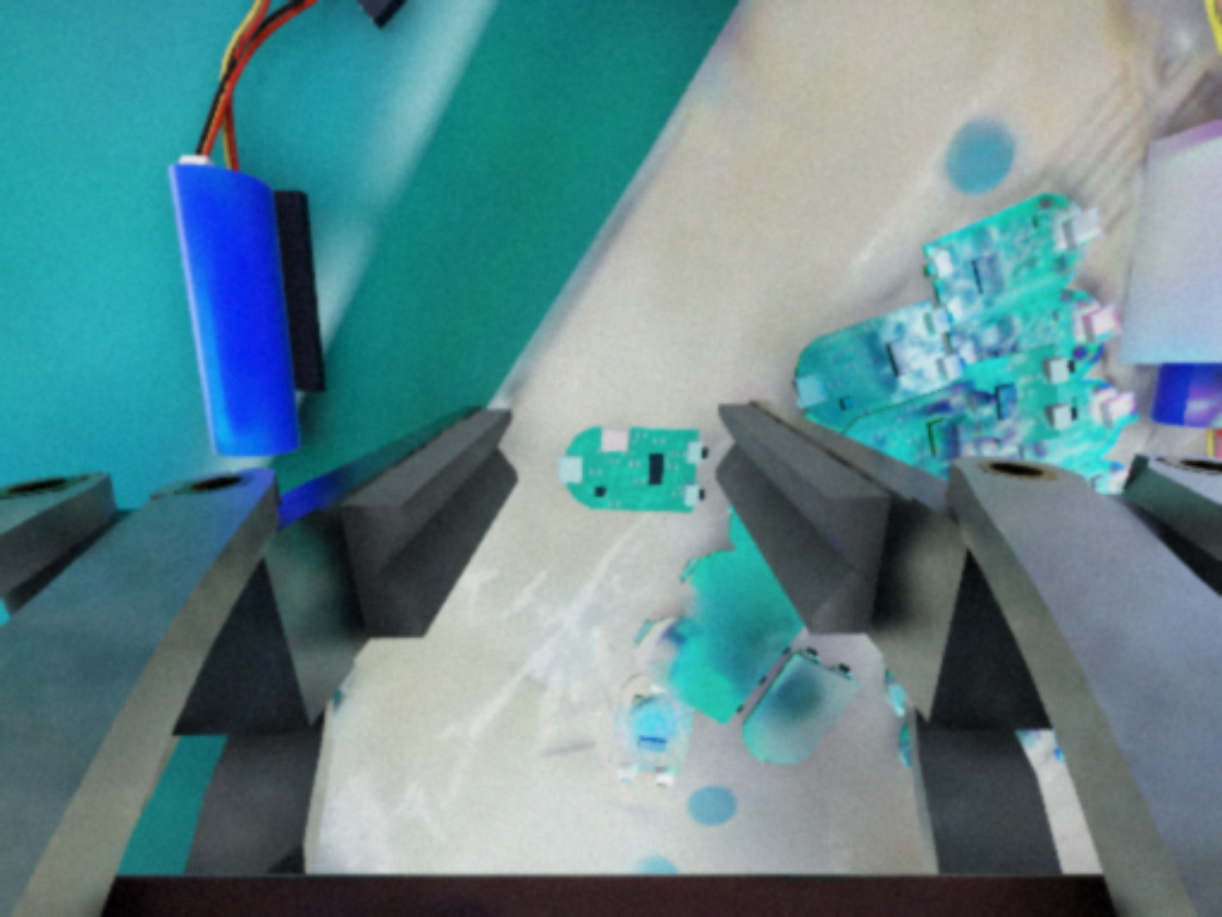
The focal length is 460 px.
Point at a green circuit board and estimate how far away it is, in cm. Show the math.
Pixel: (595, 457)
Edge pixels: (558, 466), (696, 471)
Apparent size = sqrt((696 - 558)^2 + (471 - 466)^2) = 138 px
Physical size ≈ 3.9 cm
Distance = focal length * physical size / apparent size = 460 * 3.9 / 138 = 13.0 cm
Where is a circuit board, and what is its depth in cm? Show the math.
Pixel: (1013, 383)
Edge pixels: (1009, 353), (1031, 441)
Apparent size = sqrt((1031 - 1009)^2 + (441 - 353)^2) = 91 px
Physical size ≈ 2.4 cm
Distance = focal length * physical size / apparent size = 460 * 2.4 / 91 = 12.1 cm
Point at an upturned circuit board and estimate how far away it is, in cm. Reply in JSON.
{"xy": [800, 710], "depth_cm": 14.3}
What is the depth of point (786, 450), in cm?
7.4
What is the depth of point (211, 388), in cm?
11.3
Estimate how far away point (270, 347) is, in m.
0.117
